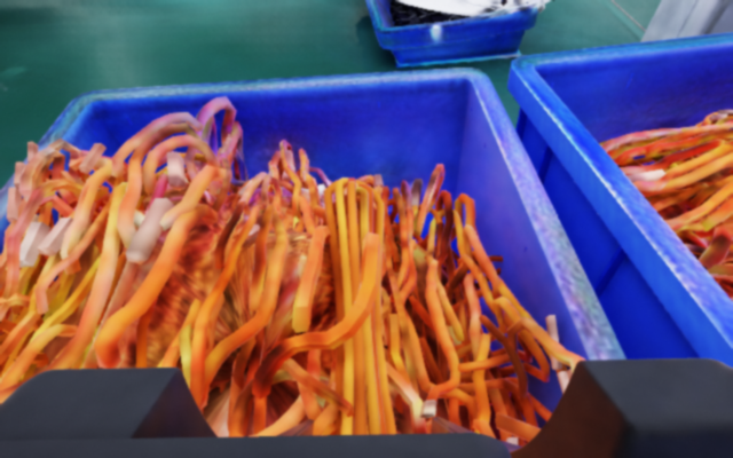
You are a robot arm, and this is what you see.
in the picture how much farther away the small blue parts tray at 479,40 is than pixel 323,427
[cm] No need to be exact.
45

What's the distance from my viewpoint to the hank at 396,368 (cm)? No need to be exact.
18

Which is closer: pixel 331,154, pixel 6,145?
pixel 331,154

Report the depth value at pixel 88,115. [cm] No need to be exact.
30

